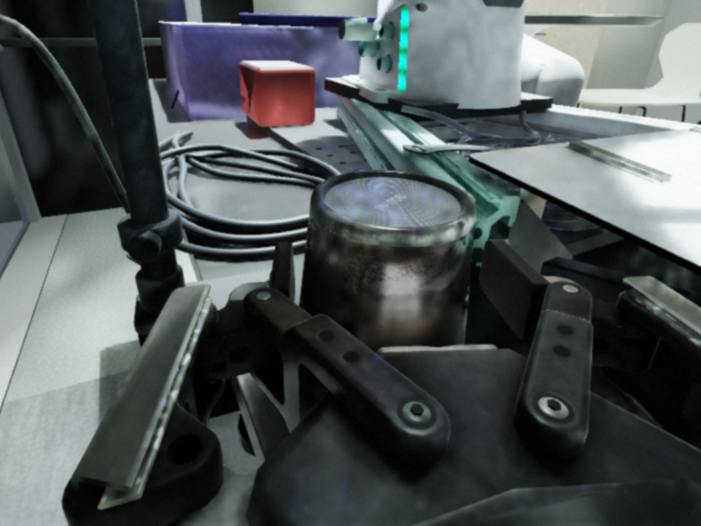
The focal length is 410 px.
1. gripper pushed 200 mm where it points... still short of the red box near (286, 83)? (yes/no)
yes
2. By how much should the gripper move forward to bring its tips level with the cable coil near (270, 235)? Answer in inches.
approximately 2.6 in
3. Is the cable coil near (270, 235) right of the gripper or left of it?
left
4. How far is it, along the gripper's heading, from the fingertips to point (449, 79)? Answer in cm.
approximately 23.4 cm
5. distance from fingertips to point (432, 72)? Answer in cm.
approximately 26.2 cm
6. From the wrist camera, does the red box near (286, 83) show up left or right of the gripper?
left
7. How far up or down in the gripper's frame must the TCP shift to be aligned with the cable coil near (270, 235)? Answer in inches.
down by 0.8 in
